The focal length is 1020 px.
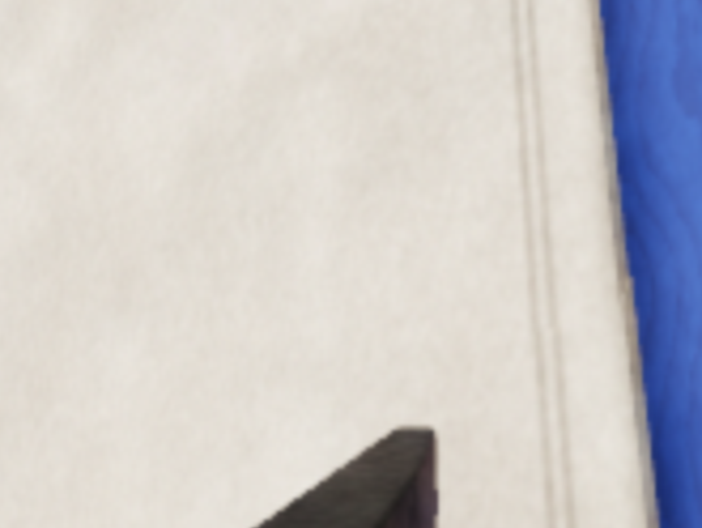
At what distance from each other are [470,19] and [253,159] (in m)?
0.07

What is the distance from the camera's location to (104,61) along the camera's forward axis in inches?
12.82

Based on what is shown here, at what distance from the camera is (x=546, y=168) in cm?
19.1

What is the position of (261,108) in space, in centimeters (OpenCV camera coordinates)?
(-2.1, -3.9, 26.2)

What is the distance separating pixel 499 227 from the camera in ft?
0.64

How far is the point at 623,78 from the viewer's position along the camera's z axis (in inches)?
7.50

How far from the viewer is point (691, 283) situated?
6.57 inches

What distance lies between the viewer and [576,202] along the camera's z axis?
0.18 meters

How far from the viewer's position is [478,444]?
0.600 ft

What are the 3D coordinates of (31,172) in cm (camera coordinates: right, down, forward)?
(-9.4, -2.8, 33.4)

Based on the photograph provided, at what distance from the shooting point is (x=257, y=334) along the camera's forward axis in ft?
0.77

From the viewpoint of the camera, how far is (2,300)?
0.32 m

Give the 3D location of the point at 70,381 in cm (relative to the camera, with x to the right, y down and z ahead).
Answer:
(-7.0, 3.0, 28.3)
